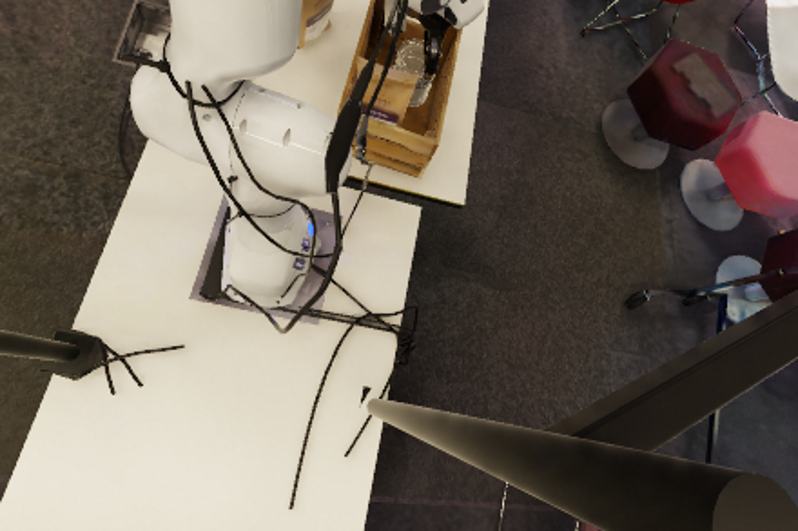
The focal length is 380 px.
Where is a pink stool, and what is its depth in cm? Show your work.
Location: (764, 158)
Edge pixels: (727, 136), (776, 217)
Span in the image = √((776 − 727)² + (217 − 136)²) = 95 px
True span ≈ 47.2 cm
Distance from the camera = focal length × true span / span in the image = 380 × 47.2 / 95 = 188.8 cm
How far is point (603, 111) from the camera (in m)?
2.15
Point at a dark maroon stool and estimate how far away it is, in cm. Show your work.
Location: (664, 111)
Edge pixels: (636, 75), (706, 144)
Span in the image = √((706 − 636)² + (144 − 75)²) = 98 px
True span ≈ 47.4 cm
Distance from the camera = focal length × true span / span in the image = 380 × 47.4 / 98 = 183.8 cm
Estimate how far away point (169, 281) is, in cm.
74.1
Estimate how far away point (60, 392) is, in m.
0.66
